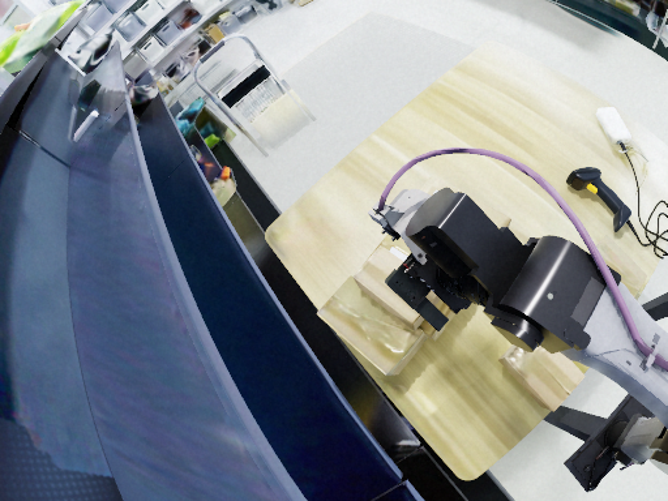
**What's the depth to the white power bank at (612, 120)? I need it in centimeters. Round it. Return JSON.**
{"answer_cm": 60}

**If I'm looking through this camera, how far away is the taped brown parcel at (384, 343)? I need it in centimeters. Round it. Return JSON.**
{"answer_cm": 55}

**depth of the dark barcode scanner at (590, 175) relative to the point at (465, 260), how much more
I need it in centimeters. Round it. Return JSON.**
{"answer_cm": 31}

**If I drew a straight line from the white power bank at (612, 120) to the point at (535, 392), how long would it be? I need it in centimeters. Round it. Return JSON.**
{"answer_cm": 72}

**please estimate depth for the point at (565, 322)
I need it in centimeters. Round it. Return JSON.**
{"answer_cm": 18}

